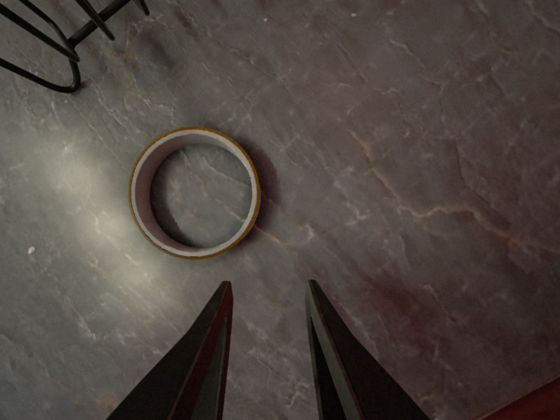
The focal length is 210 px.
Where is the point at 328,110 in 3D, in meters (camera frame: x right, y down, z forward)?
(0.031, -0.069, 0.159)

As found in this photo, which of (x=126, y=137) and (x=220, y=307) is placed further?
(x=126, y=137)

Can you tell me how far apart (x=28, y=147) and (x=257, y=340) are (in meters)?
0.223

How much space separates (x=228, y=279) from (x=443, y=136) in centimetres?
18.4

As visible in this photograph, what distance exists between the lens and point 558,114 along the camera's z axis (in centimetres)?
17.2

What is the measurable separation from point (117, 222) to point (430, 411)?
0.878 feet

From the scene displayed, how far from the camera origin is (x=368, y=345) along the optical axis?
154 mm

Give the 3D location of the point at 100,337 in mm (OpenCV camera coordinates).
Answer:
(-137, 97, 138)

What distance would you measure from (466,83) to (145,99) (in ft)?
0.751

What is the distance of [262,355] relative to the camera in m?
0.147

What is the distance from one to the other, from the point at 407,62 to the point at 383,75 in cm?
1.8

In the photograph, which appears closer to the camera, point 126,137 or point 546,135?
point 126,137

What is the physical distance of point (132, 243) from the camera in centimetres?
14.3

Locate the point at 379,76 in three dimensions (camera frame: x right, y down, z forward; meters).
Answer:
(0.067, -0.093, 0.163)

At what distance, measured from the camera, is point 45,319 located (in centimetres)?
13.5

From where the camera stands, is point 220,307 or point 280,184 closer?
point 220,307

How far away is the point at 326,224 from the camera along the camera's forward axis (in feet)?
0.509

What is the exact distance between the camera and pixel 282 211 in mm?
153

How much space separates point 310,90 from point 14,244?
24.9cm

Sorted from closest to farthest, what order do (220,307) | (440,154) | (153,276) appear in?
(220,307) < (153,276) < (440,154)

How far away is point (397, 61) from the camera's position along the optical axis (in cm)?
16.4

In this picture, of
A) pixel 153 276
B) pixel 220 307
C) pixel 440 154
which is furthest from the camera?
pixel 440 154

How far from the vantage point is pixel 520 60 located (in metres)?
0.172
